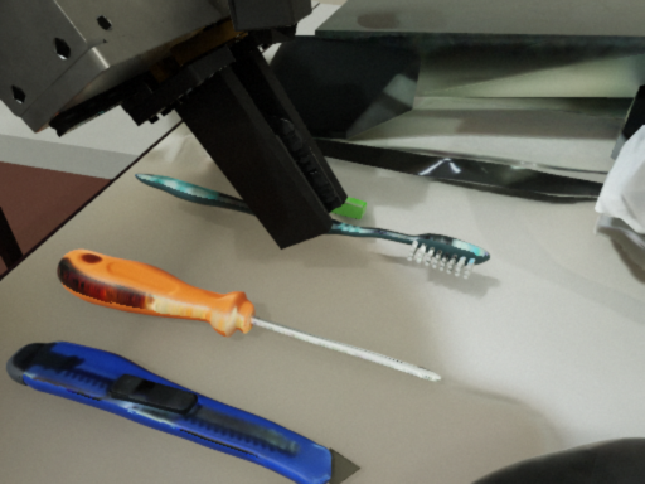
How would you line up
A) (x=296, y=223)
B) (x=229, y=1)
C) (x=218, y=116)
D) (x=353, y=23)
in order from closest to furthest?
(x=229, y=1) < (x=218, y=116) < (x=296, y=223) < (x=353, y=23)

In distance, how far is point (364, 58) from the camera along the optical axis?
37.3 cm

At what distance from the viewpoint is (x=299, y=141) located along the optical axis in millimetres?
202

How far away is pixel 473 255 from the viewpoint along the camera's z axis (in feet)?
0.646

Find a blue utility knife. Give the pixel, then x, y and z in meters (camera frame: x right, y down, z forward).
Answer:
(112,371), at (-0.078, 0.048, 0.168)

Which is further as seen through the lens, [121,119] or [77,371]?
[121,119]

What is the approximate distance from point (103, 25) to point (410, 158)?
0.799 ft

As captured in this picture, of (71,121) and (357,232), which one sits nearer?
(71,121)

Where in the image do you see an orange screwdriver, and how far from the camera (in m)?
(189, 301), 0.191 m

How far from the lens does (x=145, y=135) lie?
345 mm

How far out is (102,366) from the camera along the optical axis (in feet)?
0.554

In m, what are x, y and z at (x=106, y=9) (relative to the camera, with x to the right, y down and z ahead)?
(-0.059, -0.064, 0.124)

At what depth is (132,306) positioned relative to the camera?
192 millimetres

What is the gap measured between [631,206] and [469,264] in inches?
4.35

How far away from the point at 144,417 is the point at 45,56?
0.116 m

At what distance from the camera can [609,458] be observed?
131mm

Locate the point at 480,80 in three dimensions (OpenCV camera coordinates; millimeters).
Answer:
(140, -143, 400)

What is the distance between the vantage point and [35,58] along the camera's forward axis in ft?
0.407

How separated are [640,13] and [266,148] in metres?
0.376
